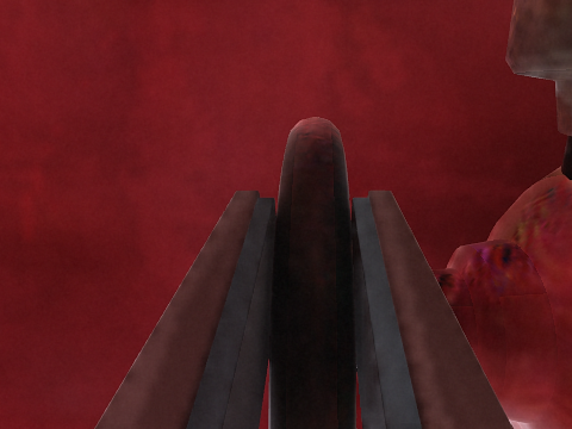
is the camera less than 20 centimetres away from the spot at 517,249 Yes
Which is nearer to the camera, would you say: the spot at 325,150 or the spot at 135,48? spot at 325,150
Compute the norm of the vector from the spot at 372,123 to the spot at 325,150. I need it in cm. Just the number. 14.2
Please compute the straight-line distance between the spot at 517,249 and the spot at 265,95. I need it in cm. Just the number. 15.2
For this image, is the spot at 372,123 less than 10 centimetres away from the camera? No
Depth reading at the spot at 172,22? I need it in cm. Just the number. 20.6
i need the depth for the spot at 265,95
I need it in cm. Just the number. 21.0
